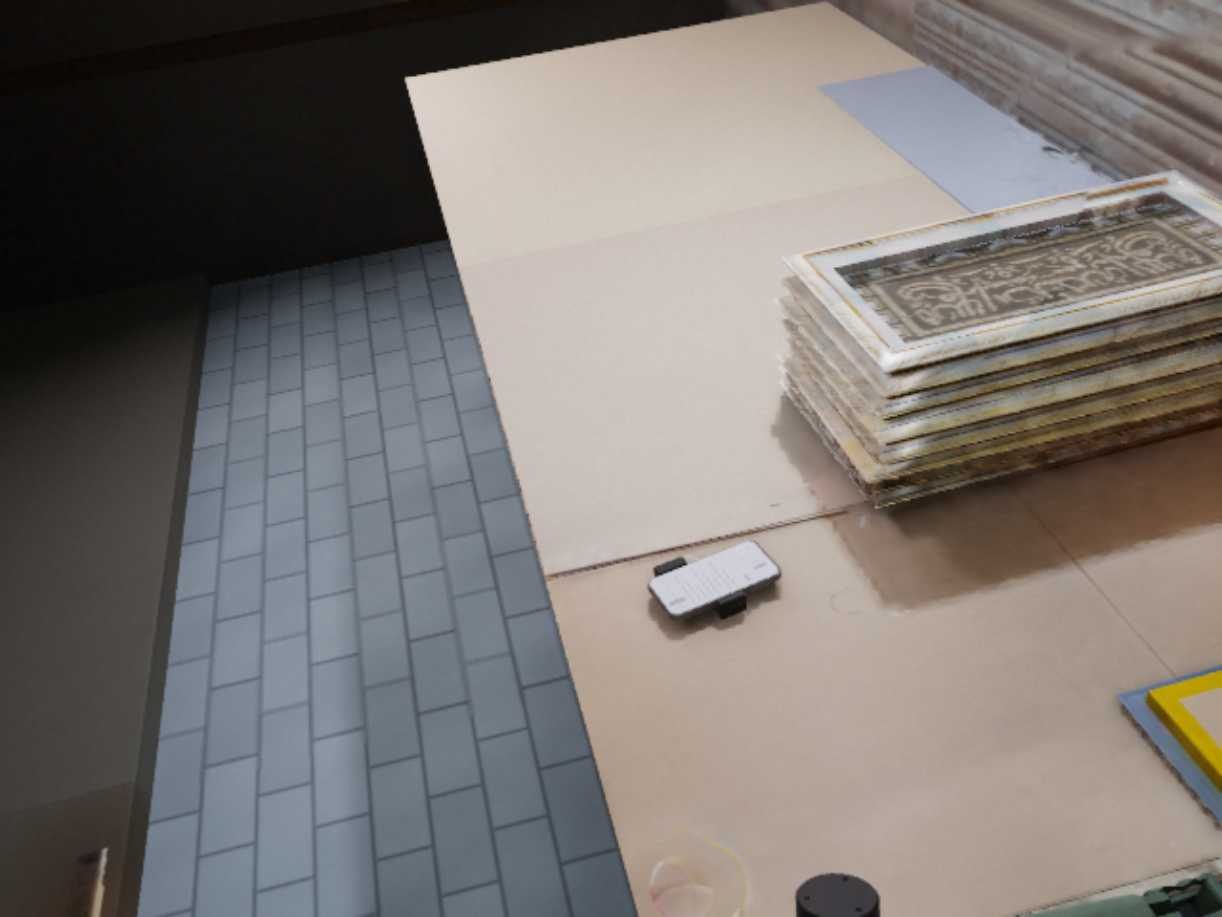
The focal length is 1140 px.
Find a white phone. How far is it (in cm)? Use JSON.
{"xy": [715, 572], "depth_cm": 121.4}
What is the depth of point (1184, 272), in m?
1.281
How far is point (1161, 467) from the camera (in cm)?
130.7
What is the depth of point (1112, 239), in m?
1.358
